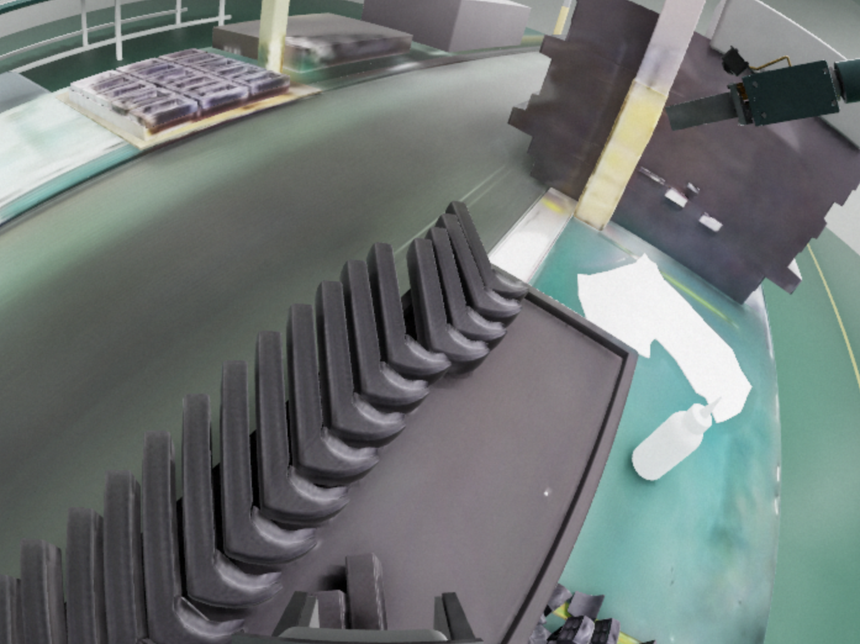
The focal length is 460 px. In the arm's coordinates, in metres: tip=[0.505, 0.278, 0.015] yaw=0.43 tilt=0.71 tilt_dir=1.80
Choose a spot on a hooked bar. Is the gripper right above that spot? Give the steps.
Hooked bar: at (286, 545)
Where the gripper would land: (359, 633)
Error right in the image ≈ -0.032 m
Error up in the image ≈ 0.034 m
Image right, in the arm's axes = (cos(yaw), sin(yaw)) = (cos(0.43), sin(0.43)) = (0.909, 0.417)
Image up, in the arm's axes = (-sin(yaw), cos(yaw)) = (-0.417, 0.909)
Move = error right × image right + error up × image up = -0.032 × (0.909, 0.417) + 0.034 × (-0.417, 0.909) = (-0.043, 0.018) m
Target = tip + move = (0.505, 0.278) + (-0.043, 0.018) = (0.462, 0.296) m
Length of the move = √((-0.043)² + 0.018²) = 0.047 m
Lined up (within 0.02 m)? 0.047 ≥ 0.02, so no
